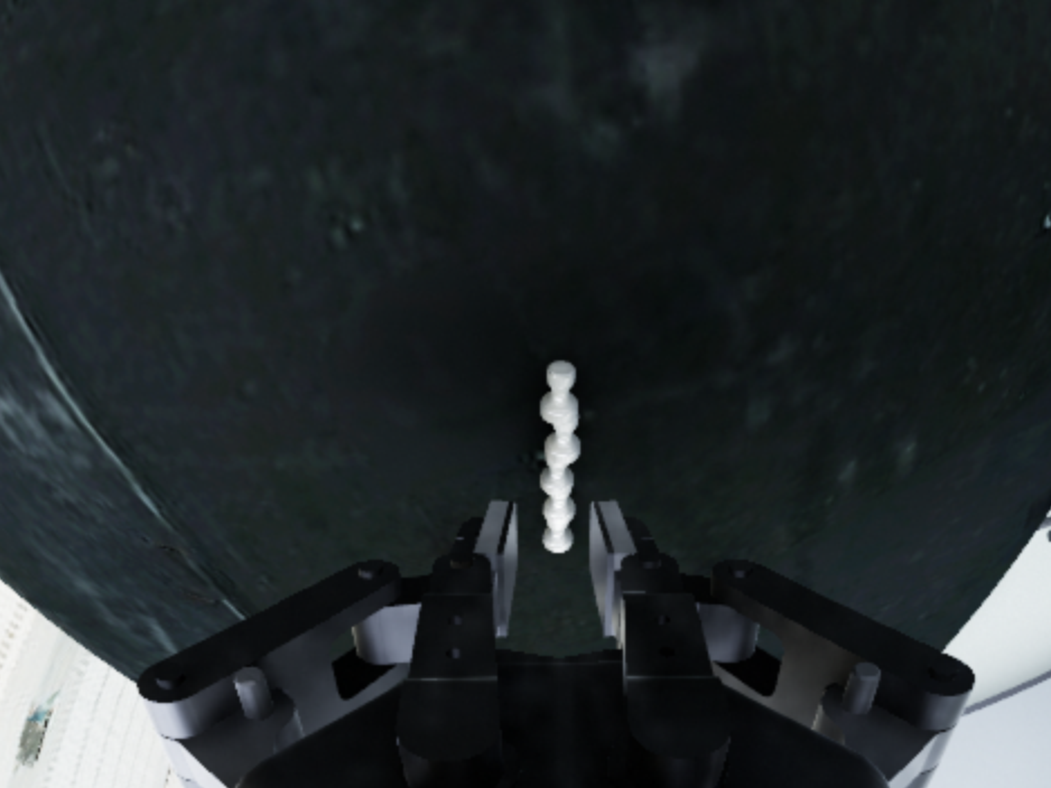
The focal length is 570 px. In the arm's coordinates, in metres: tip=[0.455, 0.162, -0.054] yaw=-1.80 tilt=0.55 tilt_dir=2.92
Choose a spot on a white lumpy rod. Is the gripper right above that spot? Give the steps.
White lumpy rod: pixel (554, 536)
Going straight down, the gripper lands at: (552, 469)
Offset right in the picture ≈ 0.001 m
Offset up in the picture ≈ -0.035 m
Picture right, in the arm's axes = (cos(yaw), sin(yaw)) = (cos(-1.80), sin(-1.80)) = (-0.227, -0.974)
Picture up, in the arm's axes = (-sin(yaw), cos(yaw)) = (0.974, -0.227)
Move = offset right * picture right + offset up * picture up = 0.001 * (-0.227, -0.974) + (-0.035) * (0.974, -0.227) = (-0.034, 0.007) m
Target = tip + move = (0.455, 0.162) + (-0.034, 0.007) = (0.421, 0.169) m
Distance to move = sqrt((-0.034)^2 + 0.007^2) = 0.035 m
Lined up (within 0.02 m)? 0.035 >= 0.02, so no
